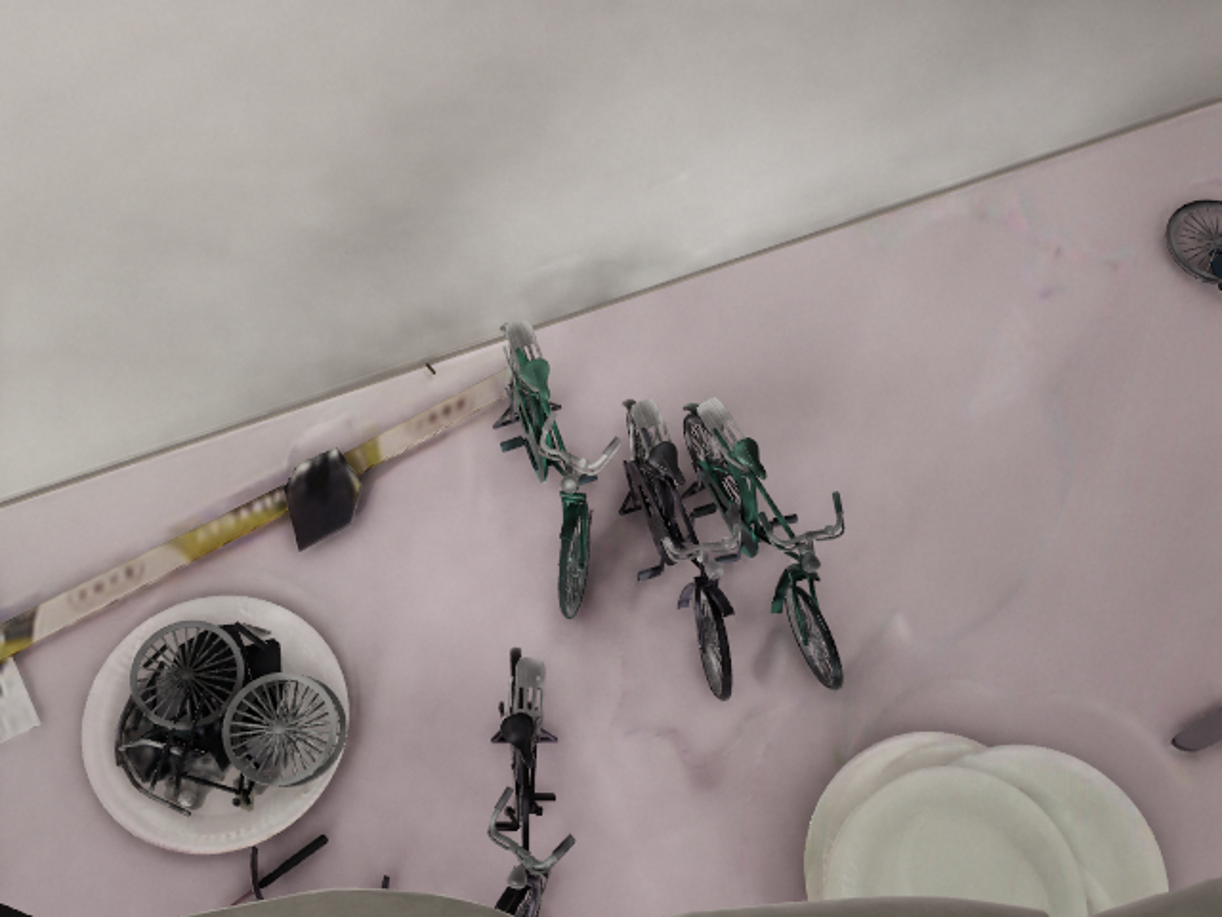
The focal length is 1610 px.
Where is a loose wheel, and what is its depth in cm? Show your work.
Position in the image: (184, 675)
Opposite edges: (129, 675), (243, 675)
Size in the image = 243 - 129 = 114 px
True size ≈ 6.4 cm
Distance = focal length × true size / size in the image = 1610 × 6.4 / 114 = 90.4 cm
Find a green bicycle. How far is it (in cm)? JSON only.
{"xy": [709, 417], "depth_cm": 91.4}
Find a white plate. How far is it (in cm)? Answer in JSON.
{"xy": [222, 820], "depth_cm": 88.8}
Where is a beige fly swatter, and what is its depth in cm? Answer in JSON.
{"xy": [249, 512], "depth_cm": 96.3}
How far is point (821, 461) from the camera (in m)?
0.99
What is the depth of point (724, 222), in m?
1.01
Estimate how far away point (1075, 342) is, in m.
1.03
